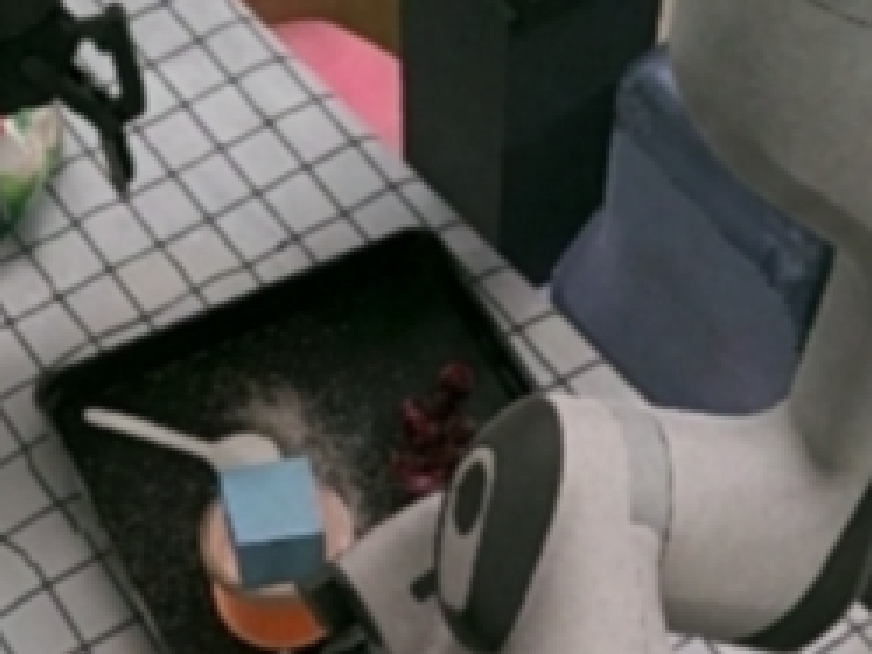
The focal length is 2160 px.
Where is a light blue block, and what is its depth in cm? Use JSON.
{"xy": [278, 540], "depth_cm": 116.6}
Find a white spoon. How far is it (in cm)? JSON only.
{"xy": [250, 452], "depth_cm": 132.2}
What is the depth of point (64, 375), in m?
1.338
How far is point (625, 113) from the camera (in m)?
1.470
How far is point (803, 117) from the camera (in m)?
0.735
